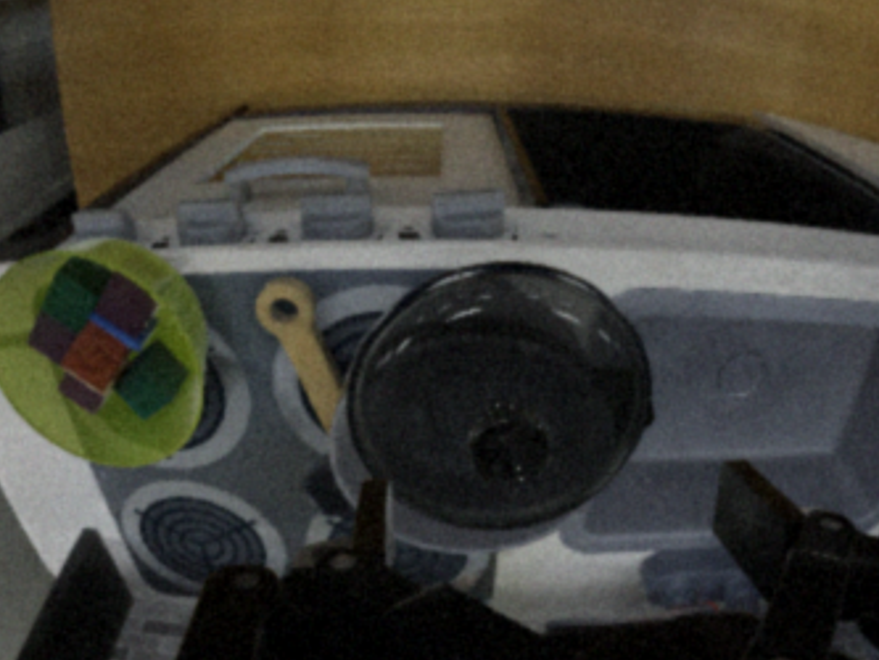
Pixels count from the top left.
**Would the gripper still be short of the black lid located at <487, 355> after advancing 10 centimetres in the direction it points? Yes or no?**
No.

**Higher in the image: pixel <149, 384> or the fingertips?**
Pixel <149, 384>.

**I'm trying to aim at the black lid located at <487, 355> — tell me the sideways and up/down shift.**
Left by 1.3 centimetres, then up by 2.3 centimetres.

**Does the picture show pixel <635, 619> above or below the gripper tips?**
Below.

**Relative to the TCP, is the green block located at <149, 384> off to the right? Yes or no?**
No.

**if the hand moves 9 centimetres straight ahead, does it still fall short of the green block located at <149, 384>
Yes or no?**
Yes.

